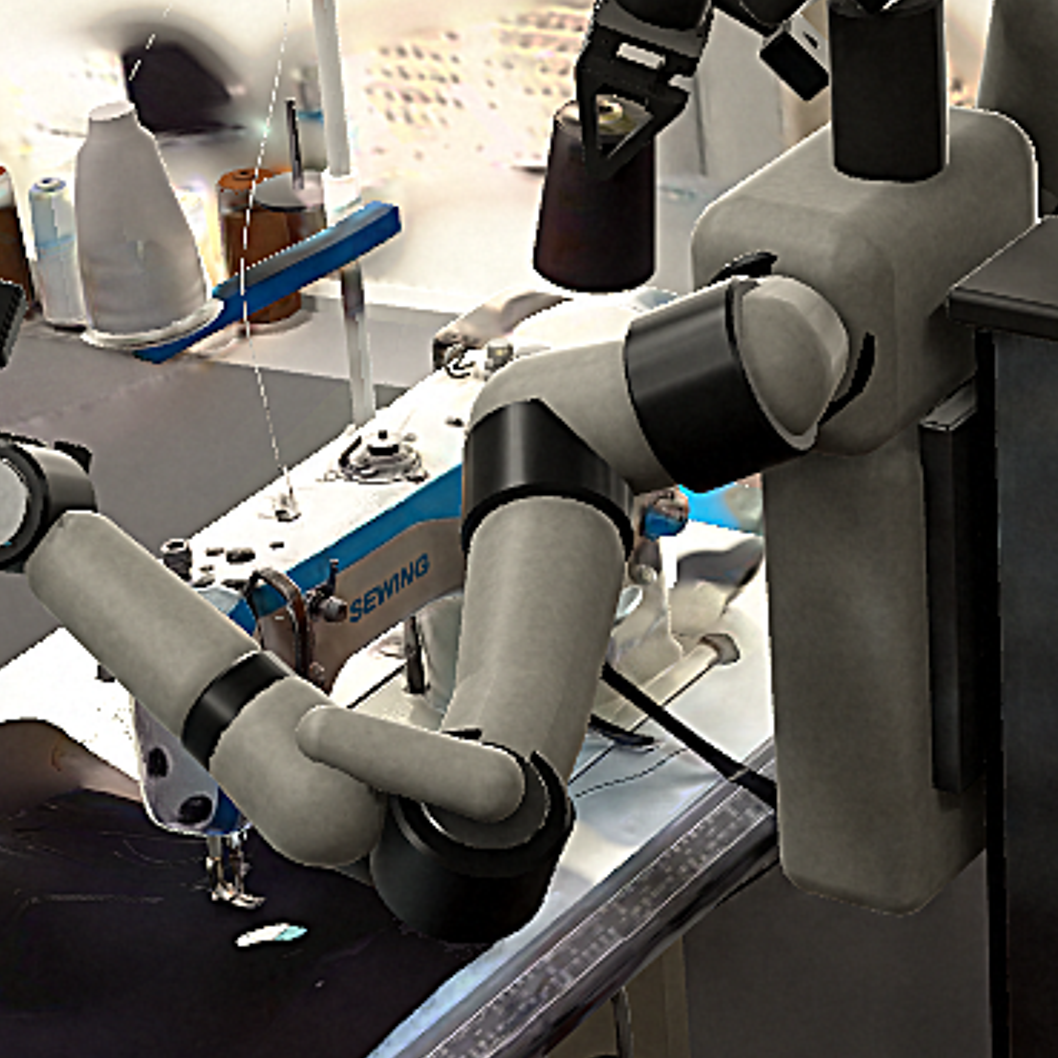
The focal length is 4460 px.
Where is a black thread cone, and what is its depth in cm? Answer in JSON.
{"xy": [574, 213], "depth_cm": 264.5}
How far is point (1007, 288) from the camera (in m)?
2.253
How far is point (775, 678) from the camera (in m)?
2.415
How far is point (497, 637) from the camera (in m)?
2.178
